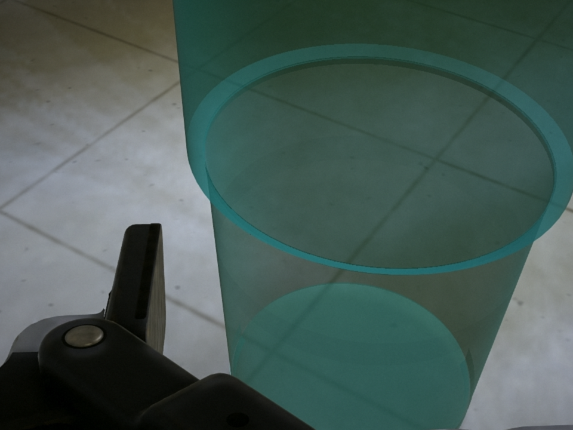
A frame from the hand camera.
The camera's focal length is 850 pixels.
Q: what's the real distance the spot at pixel 96,63 to the spot at pixel 45,127
Measure in cm.
A: 5cm
Q: which is nearer, the spot at pixel 179,410 or the spot at pixel 48,65
A: The spot at pixel 179,410 is the nearer one.
Q: What is the direct line distance between the spot at pixel 50,336 and the spot at pixel 45,292? Measure in cm.
A: Around 15cm, point to point.
Q: Depth check: which is nearer the camera, the spot at pixel 50,336 or the spot at pixel 6,208?
A: The spot at pixel 50,336, it seems.
Q: Please tell me whether the spot at pixel 96,63 or the spot at pixel 45,292 is farther from the camera.
A: That would be the spot at pixel 96,63.
Q: Need depth of the spot at pixel 45,127 from the camera. Measure in cm.
A: Close to 32cm.
Q: How far is the spot at pixel 48,65 to the spot at pixel 6,208? Measure in cm.
A: Close to 9cm.
